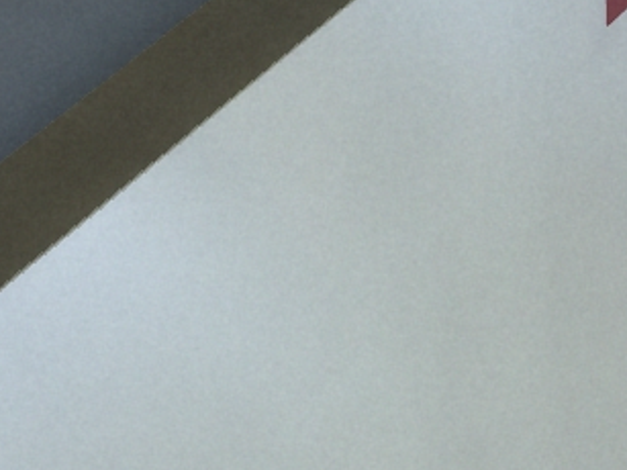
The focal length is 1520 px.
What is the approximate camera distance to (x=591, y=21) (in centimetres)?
27.2

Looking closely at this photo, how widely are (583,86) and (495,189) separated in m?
0.026

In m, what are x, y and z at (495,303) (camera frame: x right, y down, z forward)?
(0.036, 0.013, 0.297)

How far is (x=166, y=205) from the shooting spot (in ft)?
0.685

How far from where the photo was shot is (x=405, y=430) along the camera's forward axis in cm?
29.4

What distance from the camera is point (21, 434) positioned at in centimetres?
20.9

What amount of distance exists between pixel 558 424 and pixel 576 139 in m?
0.087

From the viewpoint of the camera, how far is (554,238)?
0.303 m

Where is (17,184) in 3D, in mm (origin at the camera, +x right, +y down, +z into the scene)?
(-39, -7, 204)

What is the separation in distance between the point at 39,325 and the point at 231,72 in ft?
0.143

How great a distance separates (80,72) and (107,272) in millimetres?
45

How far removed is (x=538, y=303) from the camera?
12.26 inches

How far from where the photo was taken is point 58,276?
199 millimetres

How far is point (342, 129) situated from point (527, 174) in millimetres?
62

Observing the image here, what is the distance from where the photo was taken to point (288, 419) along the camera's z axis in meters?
0.260

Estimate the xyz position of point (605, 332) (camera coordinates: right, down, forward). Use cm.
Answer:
(6.6, 2.2, 34.5)

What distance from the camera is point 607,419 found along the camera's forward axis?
373mm

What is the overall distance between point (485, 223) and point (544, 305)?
4.3 cm
